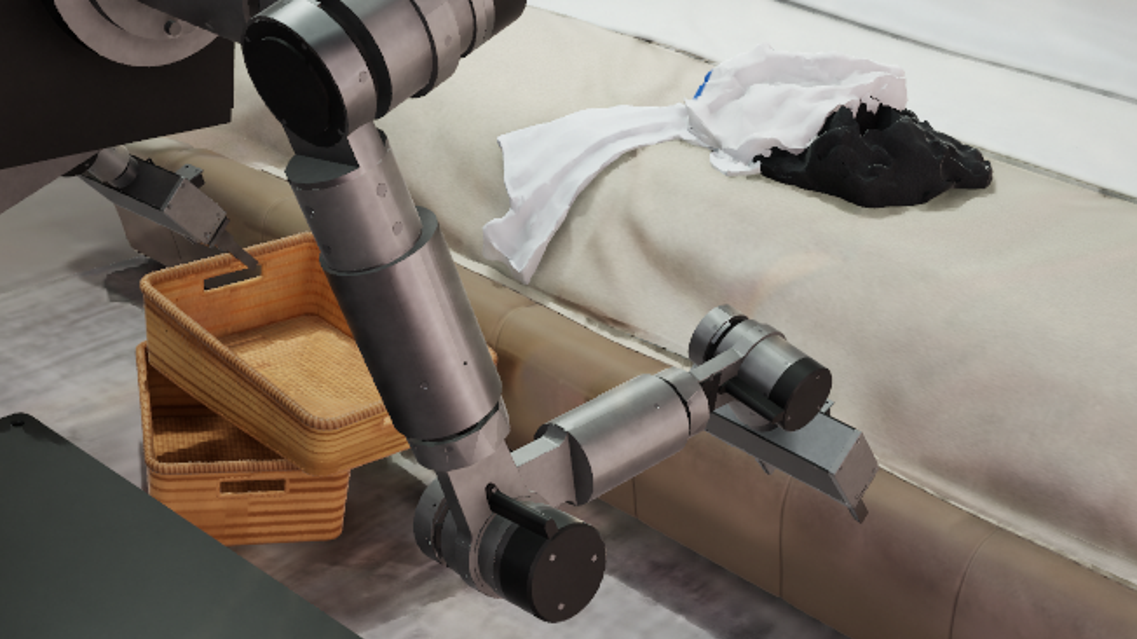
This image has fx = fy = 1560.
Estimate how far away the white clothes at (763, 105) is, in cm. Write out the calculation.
Physical span ≈ 24.8 cm
Opposite edges: (694, 134), (871, 60)
Span in the image = √((871 - 694)² + (134 - 60)²) = 192 px
Distance = focal length · physical span / span in the image = 1560 · 24.8 / 192 = 201.5 cm
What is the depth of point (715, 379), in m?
1.100
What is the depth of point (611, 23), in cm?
245.2
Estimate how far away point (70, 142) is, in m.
0.951
